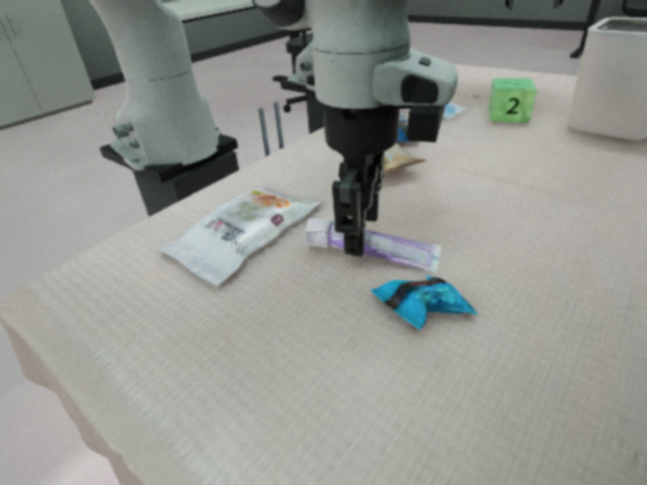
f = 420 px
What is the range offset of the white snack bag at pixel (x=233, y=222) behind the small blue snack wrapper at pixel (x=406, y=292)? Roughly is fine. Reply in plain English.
Roughly 12 cm farther from the camera.
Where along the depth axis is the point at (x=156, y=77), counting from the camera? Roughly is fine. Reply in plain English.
66 cm or so.
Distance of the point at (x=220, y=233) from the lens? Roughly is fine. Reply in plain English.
It's about 52 cm away.
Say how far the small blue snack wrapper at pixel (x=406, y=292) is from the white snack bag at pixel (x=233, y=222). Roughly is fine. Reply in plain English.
Roughly 24 cm.
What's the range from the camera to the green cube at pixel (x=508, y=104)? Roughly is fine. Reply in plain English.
I'd estimate 80 cm.
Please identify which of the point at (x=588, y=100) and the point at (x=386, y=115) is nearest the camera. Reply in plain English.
The nearer one is the point at (x=386, y=115).
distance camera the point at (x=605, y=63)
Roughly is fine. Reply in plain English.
Roughly 69 cm from the viewpoint.
